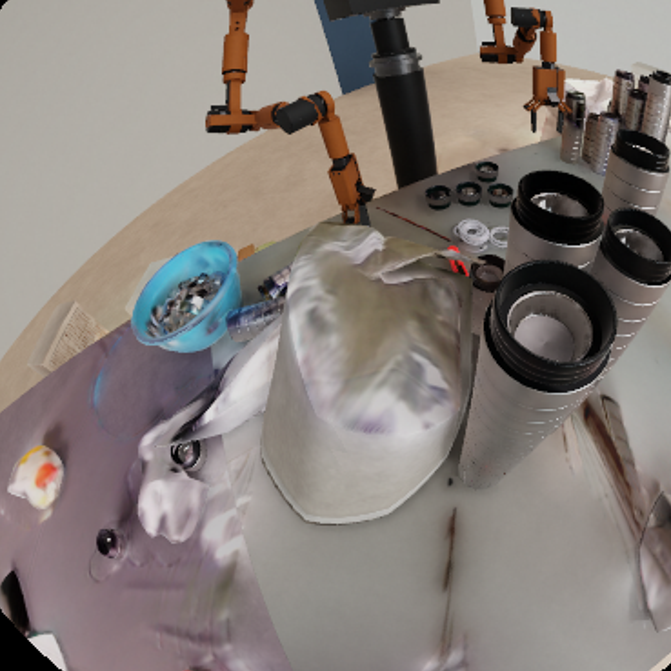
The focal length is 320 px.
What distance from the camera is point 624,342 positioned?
0.611 ft

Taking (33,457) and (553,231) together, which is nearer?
(553,231)

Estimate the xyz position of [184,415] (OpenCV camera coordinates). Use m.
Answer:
(-0.298, 0.160, 0.581)

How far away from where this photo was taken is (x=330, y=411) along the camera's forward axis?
327 mm

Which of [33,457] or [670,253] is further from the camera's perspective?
[33,457]

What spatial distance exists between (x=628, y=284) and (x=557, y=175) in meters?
0.090

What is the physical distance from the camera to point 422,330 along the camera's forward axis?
14.55 inches

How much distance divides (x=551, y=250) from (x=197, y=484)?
0.594 m

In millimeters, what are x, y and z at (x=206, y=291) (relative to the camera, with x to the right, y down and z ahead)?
(-294, -94, 692)

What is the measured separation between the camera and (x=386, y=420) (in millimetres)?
309

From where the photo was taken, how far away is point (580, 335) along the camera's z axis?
0.128m

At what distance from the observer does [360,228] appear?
1.454 ft

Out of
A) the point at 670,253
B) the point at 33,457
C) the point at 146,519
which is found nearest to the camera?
the point at 670,253

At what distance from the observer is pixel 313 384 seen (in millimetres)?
340

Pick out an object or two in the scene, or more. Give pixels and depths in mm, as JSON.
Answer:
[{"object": "crumpled grey sheet", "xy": [375, 299], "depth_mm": 385}]

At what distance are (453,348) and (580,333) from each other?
0.241m

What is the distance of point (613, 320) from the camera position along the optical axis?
0.335 ft

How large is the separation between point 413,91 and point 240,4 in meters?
0.546
